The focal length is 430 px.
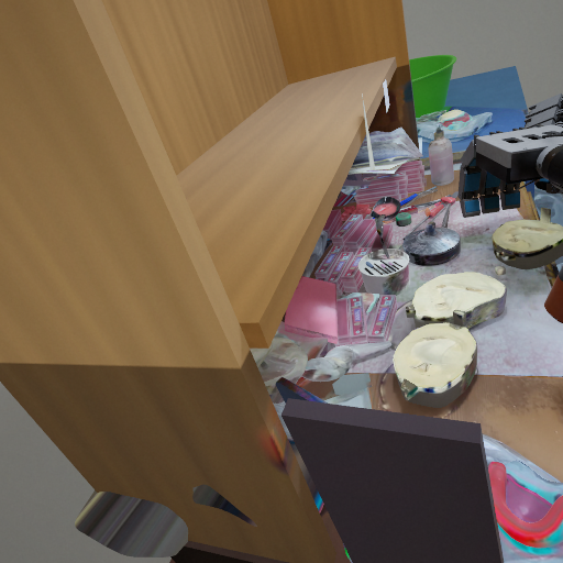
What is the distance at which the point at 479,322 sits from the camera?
570mm

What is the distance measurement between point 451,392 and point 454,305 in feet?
0.439

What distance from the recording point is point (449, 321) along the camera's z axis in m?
0.551

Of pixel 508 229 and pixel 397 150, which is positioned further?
pixel 397 150

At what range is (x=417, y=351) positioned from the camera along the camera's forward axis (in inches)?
20.55

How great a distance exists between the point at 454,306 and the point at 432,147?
48.8cm

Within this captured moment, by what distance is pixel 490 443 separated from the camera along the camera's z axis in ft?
1.396

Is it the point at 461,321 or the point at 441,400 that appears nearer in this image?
the point at 441,400

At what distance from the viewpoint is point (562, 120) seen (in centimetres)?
75.1

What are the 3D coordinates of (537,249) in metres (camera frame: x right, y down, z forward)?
(0.370, -0.047, 0.623)

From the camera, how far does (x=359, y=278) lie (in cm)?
71.4

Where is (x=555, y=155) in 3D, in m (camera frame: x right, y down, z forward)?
(0.292, -0.134, 0.459)

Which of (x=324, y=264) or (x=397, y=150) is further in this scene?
(x=397, y=150)

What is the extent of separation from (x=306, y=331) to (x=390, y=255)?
0.225m

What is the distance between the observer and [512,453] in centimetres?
41.4

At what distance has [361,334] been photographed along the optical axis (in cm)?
59.2

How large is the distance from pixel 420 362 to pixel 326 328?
0.440 ft
